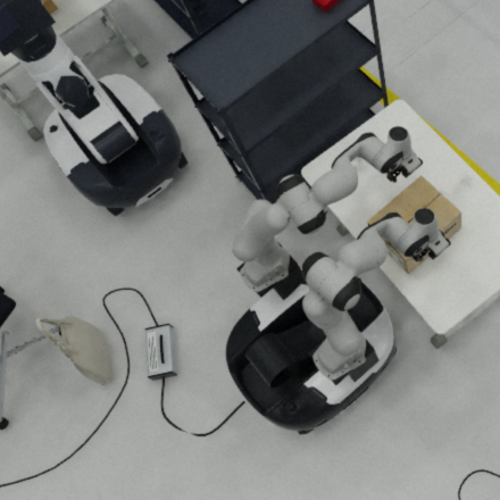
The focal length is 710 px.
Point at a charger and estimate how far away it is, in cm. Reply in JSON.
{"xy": [165, 363], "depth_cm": 346.8}
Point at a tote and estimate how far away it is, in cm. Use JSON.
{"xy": [89, 341], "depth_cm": 338.5}
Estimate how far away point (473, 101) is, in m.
3.927
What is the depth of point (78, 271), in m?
3.813
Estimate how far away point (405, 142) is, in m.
2.619
